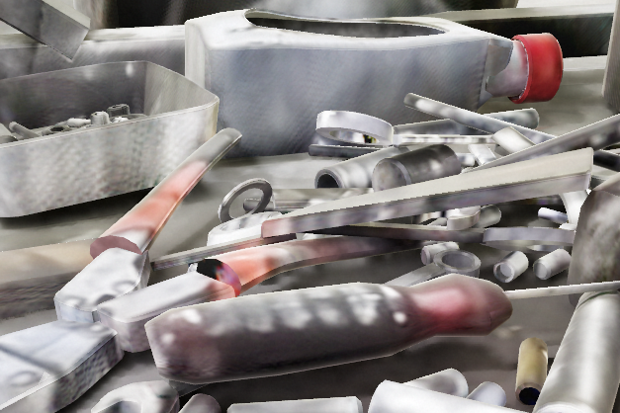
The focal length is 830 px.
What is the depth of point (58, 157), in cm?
38.1
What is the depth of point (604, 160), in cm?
37.1
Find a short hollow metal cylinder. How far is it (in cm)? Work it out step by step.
Location: (505, 271)
Opposite edges: (496, 277), (525, 255)
Span in the image = √((525 - 496)² + (277 - 255)²) = 36 px
True span ≈ 1.5 cm
Distance from the camera = focal length × true span / span in the image = 830 × 1.5 / 36 = 34.6 cm
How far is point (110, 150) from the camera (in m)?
0.390
